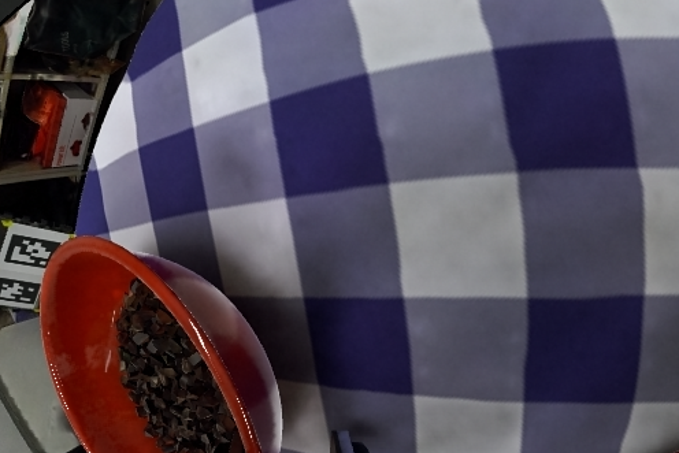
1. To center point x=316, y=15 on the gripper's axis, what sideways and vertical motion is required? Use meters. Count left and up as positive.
-0.010, 0.174
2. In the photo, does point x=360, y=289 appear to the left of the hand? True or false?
false
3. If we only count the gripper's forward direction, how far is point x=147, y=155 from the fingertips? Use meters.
0.066
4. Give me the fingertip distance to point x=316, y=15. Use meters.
0.174
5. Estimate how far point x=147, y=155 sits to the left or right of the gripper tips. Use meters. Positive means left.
0.076
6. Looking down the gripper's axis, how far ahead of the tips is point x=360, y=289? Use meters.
0.005
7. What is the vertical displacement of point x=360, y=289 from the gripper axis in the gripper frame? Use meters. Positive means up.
0.068
